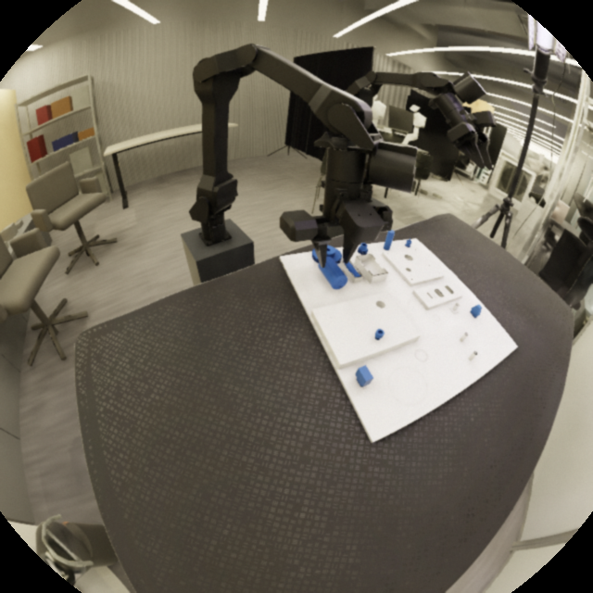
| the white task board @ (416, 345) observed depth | 37.1 centimeters |
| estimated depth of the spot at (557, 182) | 83.6 centimeters |
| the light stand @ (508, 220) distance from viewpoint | 71.4 centimeters |
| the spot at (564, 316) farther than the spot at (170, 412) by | 17.5 centimeters |
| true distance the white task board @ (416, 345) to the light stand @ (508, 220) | 81.5 centimeters |
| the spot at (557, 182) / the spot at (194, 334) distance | 198.7 centimeters |
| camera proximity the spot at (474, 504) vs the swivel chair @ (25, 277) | The spot at (474, 504) |
